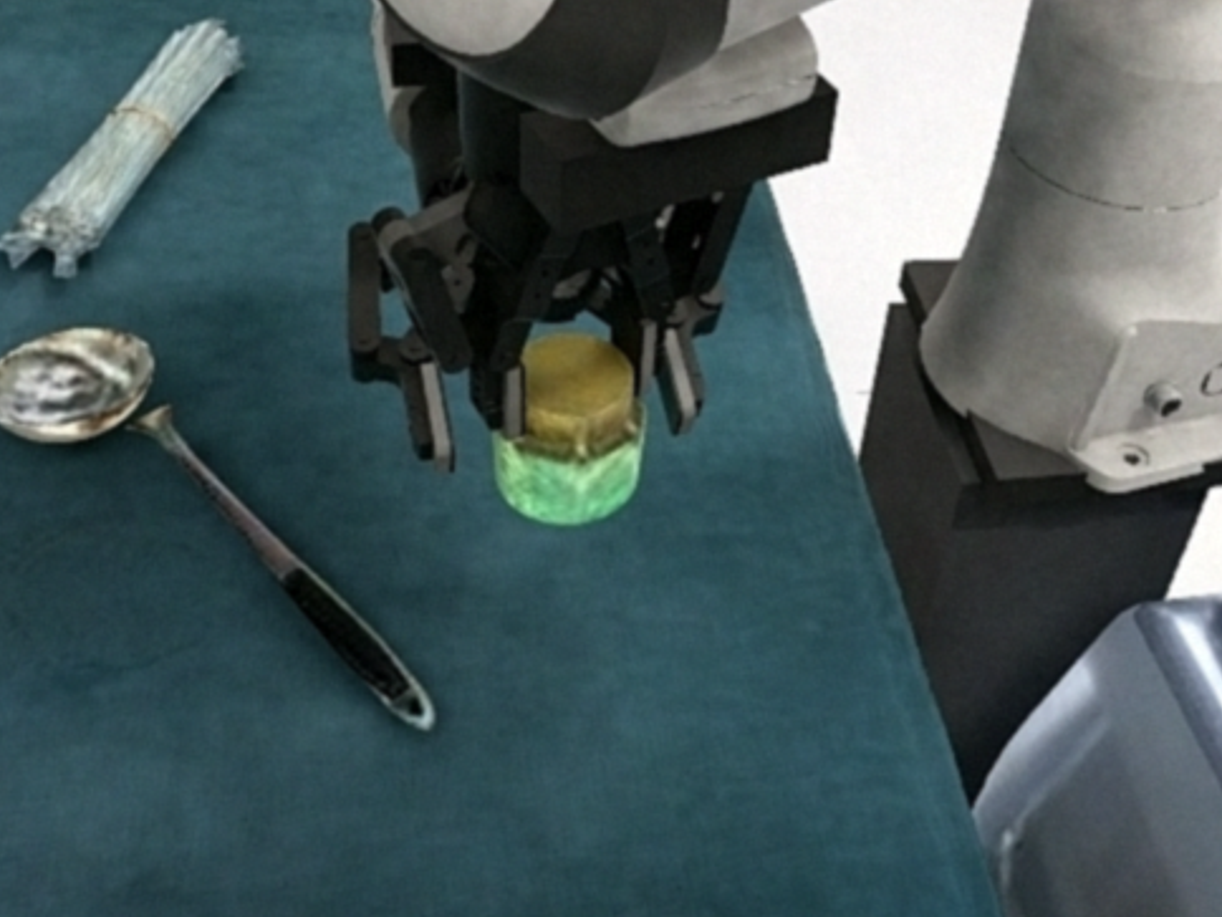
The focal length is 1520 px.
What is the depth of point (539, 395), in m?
0.557
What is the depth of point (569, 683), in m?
0.627
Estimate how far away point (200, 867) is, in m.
0.547
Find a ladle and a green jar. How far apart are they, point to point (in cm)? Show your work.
Ladle: at (97, 362), depth ≈ 72.5 cm
Green jar: at (541, 471), depth ≈ 56.1 cm
Difference across the image ≈ 24.1 cm
Depth difference = 72.5 - 56.1 = 16.4 cm
Total distance = √(difference across the image² + depth difference²) = √(24.1² + 16.4²) = 29.2 cm
